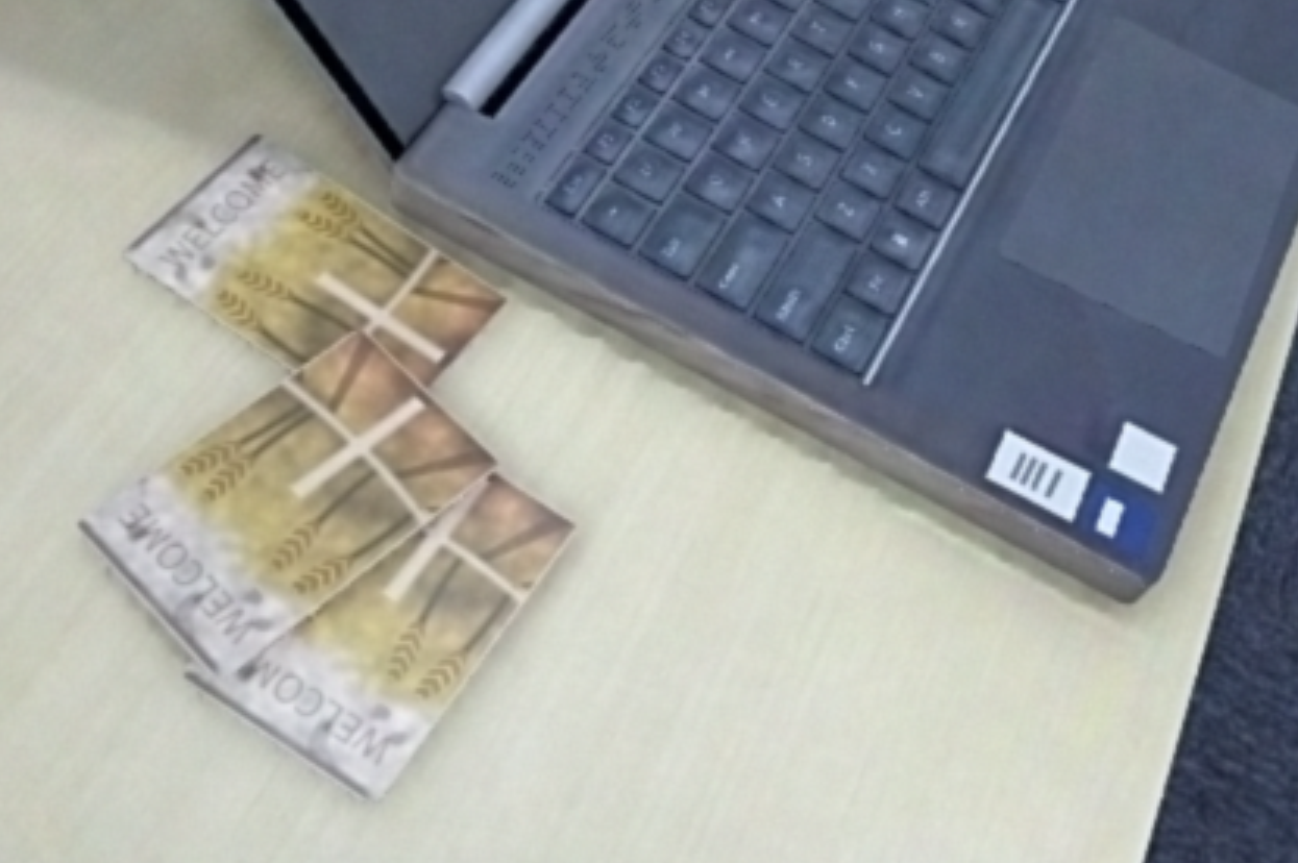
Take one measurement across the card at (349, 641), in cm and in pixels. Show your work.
True span: about 7.1 cm
Opposite edges: (276, 743), (451, 503)
Span in the image = sqrt((451 - 276)^2 + (743 - 503)^2) = 297 px
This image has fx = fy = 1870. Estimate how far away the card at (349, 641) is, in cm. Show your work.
Distance from the camera = focal length * true span / span in the image = 1870 * 7.1 / 297 = 44.7 cm
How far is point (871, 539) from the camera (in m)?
0.500
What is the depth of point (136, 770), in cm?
41.2
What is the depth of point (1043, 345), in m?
0.534
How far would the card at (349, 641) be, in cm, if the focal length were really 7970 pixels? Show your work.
Distance from the camera = focal length * true span / span in the image = 7970 * 7.1 / 297 = 190.5 cm
